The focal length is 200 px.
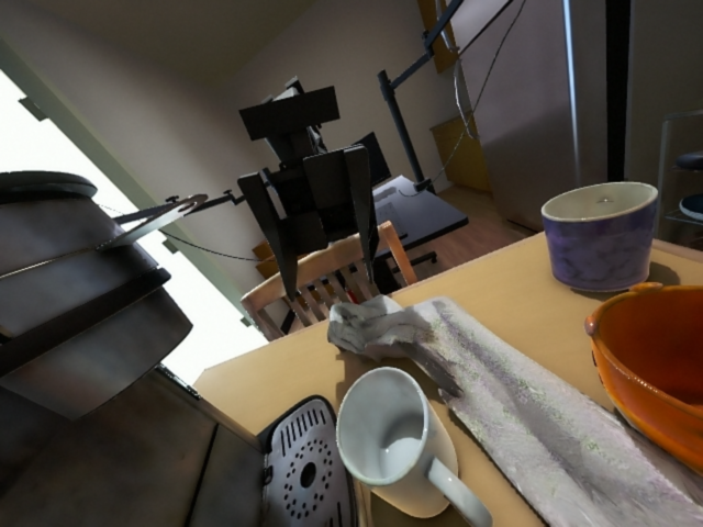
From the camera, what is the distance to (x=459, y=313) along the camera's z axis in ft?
0.766

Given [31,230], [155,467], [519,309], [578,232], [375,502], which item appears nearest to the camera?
[31,230]

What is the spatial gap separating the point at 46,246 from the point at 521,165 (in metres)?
1.649

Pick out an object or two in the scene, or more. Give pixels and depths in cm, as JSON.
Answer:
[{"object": "long flat handle", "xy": [148, 227], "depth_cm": 11.5}, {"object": "white mug", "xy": [413, 478], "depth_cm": 12.6}, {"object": "white cloth", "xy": [545, 419], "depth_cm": 15.2}]

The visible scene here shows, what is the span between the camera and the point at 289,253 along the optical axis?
0.214 meters

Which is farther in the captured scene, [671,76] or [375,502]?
[671,76]

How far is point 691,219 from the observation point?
0.921 metres

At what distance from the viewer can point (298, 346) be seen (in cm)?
42.8

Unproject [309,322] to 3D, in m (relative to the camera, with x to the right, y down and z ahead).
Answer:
(-0.126, 0.175, 0.604)

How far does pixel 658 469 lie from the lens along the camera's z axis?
0.366 feet

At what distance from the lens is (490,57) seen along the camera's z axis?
1.033 metres

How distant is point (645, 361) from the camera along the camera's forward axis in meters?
0.147

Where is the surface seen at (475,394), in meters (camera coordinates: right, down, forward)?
(0.114, 0.121, 0.187)

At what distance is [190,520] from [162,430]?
0.066 meters

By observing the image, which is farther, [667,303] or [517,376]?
[517,376]

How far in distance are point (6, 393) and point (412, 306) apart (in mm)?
315

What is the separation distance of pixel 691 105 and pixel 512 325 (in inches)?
48.16

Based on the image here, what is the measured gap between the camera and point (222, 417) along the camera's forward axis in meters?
0.227
